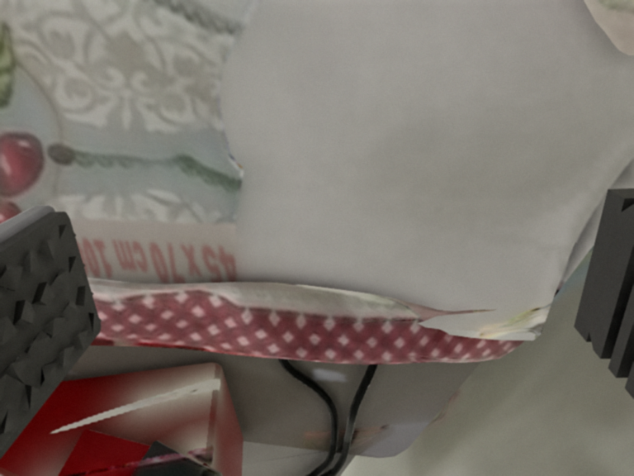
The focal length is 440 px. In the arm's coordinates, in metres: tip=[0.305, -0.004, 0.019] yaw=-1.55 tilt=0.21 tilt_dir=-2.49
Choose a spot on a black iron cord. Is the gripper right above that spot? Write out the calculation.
Black iron cord: at (333, 418)
Going straight down, the gripper lands at: (295, 81)
Error right in the image ~ 0.013 m
Error up in the image ~ -0.257 m
Image right, in the arm's axes = (cos(yaw), sin(yaw)) = (cos(-1.55), sin(-1.55)) = (0.021, -1.000)
Image up, in the arm's axes = (-sin(yaw), cos(yaw)) = (1.000, 0.021)
Move = error right * image right + error up * image up = 0.013 * (0.021, -1.000) + (-0.257) * (1.000, 0.021) = (-0.257, -0.018) m
Target = tip + move = (0.305, -0.004) + (-0.257, -0.018) = (0.048, -0.022) m
Distance to move = sqrt((-0.257)**2 + (-0.018)**2) = 0.258 m
Lined up (within 0.02 m)? 0.258 >= 0.02, so no
